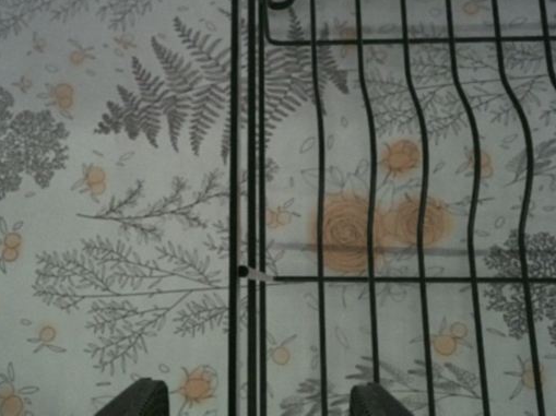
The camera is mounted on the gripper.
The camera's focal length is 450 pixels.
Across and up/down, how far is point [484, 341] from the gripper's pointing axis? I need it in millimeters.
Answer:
right: 123 mm; down: 83 mm
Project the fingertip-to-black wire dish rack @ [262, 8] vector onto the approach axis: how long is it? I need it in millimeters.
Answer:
167 mm
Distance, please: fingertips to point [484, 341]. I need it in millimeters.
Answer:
202 mm
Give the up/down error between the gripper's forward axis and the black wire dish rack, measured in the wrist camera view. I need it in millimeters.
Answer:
up: 85 mm
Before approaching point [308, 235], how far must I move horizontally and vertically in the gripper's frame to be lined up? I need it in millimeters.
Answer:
right: 29 mm; down: 35 mm
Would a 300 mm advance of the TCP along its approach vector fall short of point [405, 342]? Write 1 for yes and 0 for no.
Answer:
0
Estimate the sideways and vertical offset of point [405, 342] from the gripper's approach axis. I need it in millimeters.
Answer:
right: 81 mm; down: 85 mm
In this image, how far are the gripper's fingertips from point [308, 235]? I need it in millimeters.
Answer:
173 mm
